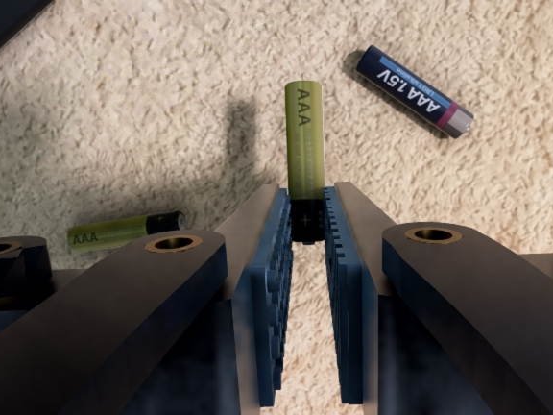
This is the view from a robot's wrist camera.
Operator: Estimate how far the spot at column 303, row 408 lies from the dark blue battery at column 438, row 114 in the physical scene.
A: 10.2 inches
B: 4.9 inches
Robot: B
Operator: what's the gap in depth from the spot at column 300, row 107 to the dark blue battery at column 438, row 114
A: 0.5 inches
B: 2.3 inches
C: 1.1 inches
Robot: C
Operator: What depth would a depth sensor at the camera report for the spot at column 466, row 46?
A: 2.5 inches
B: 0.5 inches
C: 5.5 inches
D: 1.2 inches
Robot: C
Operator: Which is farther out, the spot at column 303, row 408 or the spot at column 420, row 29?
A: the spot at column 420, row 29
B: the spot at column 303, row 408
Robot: B
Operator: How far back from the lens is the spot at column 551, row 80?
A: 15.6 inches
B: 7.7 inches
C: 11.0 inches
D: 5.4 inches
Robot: D
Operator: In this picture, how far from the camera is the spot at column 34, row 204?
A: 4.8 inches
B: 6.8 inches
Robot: B
